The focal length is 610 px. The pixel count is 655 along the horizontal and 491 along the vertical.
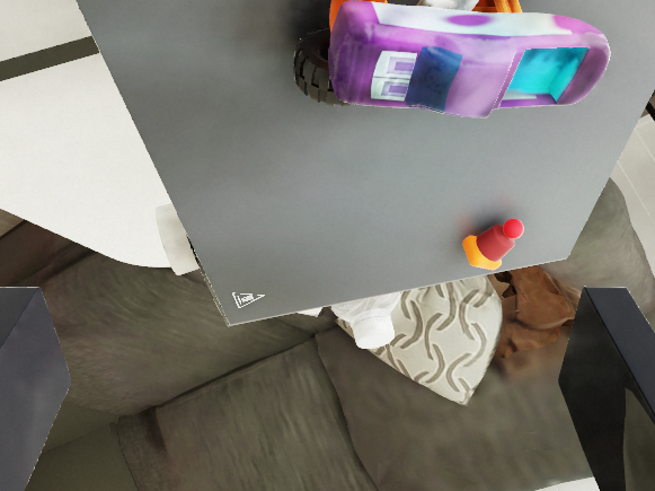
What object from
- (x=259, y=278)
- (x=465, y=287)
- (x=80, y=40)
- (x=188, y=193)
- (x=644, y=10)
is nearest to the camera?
(x=644, y=10)

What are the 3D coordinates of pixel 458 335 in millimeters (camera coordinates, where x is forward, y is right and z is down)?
(1307, 281, 194)

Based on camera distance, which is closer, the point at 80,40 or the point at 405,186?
the point at 405,186

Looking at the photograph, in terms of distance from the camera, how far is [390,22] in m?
0.147

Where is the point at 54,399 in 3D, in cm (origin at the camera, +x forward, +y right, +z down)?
(10.1, -4.5, 2.5)

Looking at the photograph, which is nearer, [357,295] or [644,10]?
[644,10]

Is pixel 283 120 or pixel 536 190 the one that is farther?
pixel 536 190

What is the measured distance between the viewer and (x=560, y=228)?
321mm

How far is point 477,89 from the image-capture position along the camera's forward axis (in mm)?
153

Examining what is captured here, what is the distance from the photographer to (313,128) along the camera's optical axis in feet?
0.734

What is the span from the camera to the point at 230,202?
25.1 centimetres

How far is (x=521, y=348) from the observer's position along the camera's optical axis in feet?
4.694

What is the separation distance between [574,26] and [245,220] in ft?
0.505

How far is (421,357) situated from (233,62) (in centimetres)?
125.5

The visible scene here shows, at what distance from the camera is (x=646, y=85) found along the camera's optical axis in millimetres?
237

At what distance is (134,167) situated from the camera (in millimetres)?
518

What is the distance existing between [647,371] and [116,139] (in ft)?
1.540

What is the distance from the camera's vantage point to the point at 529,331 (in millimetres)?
1382

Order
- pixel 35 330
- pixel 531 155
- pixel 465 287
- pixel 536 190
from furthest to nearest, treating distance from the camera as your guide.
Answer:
pixel 465 287, pixel 536 190, pixel 531 155, pixel 35 330

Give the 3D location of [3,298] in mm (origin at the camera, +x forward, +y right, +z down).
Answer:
(94, -49, 8)

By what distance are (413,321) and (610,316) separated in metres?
1.290

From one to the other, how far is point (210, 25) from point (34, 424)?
12.7 cm

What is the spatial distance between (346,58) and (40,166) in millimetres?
420
